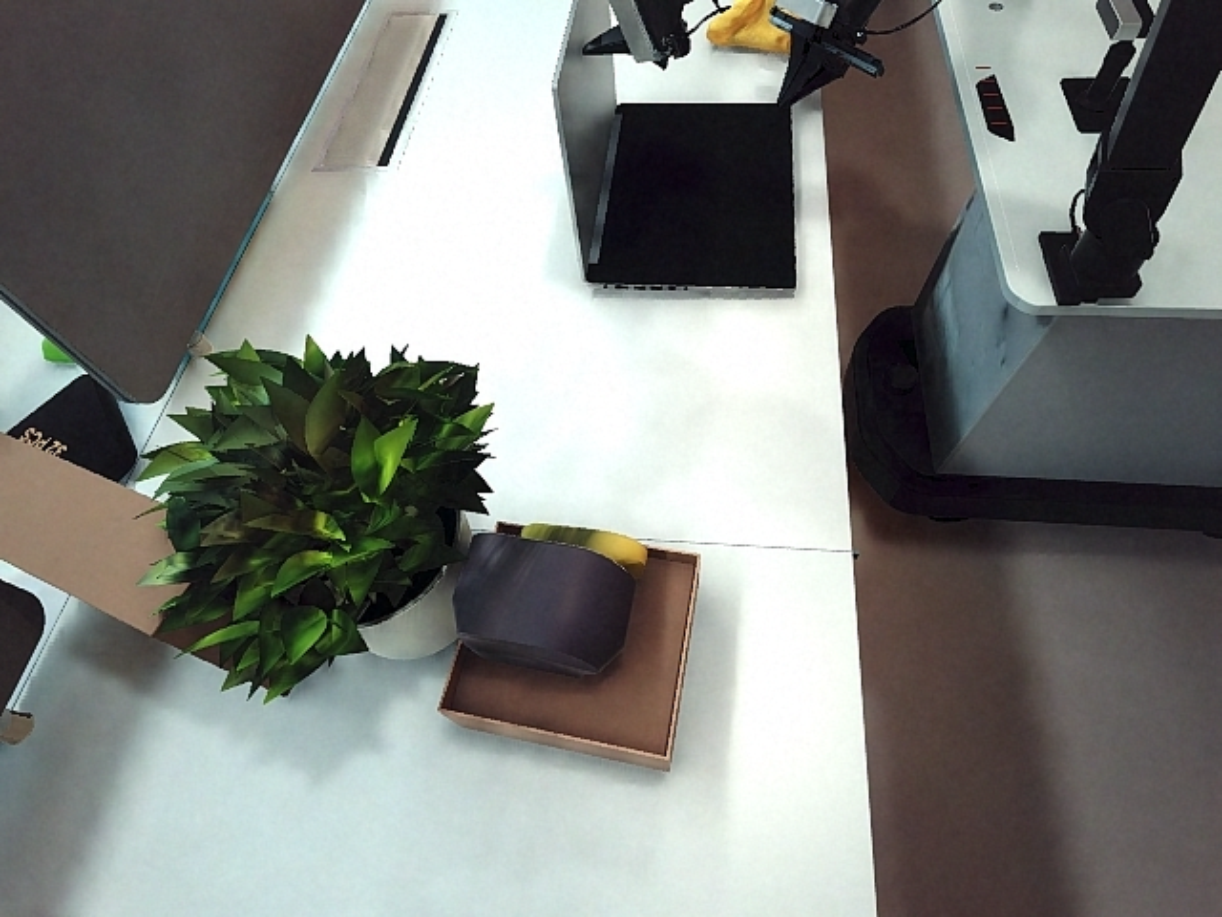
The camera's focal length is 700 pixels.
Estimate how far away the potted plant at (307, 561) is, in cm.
40.9
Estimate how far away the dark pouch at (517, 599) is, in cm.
48.2
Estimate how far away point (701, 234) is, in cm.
78.3
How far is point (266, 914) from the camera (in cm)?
49.6
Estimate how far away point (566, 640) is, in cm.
45.3
